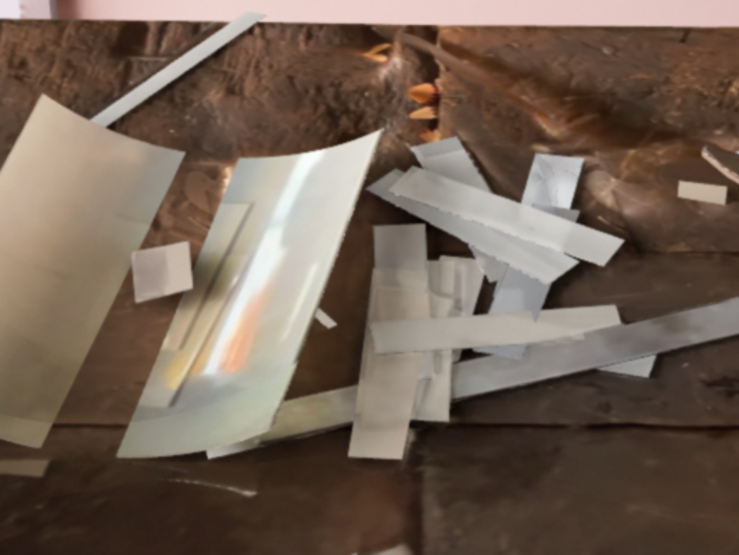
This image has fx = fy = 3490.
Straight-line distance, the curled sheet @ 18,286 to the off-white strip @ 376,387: 0.18 m.
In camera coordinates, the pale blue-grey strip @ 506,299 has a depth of 1.62 m.
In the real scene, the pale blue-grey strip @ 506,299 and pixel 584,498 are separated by 0.14 m, point to point.
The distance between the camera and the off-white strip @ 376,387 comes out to 1.57 m.
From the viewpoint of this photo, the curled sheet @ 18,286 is 1.63 m away.
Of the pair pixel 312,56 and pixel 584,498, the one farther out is pixel 312,56.
